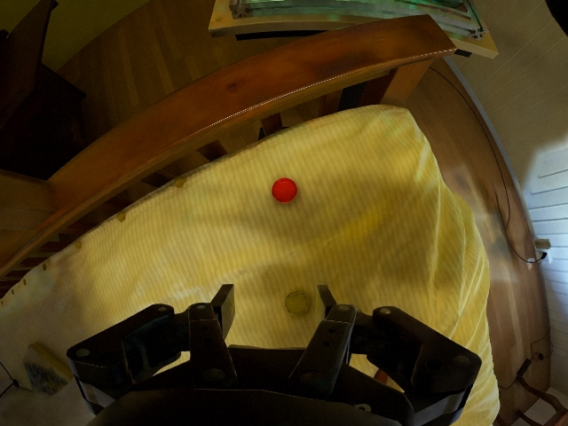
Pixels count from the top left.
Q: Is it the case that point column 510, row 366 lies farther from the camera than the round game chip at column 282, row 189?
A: Yes.
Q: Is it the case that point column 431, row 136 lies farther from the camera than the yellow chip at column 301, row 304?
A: Yes.
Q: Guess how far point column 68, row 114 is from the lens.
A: Approximately 106.9 cm.
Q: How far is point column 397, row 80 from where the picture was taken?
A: Approximately 31.8 cm.
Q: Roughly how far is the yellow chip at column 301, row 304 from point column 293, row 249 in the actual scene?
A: Approximately 7.8 cm.
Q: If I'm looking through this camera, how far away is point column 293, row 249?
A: Approximately 32.3 cm.
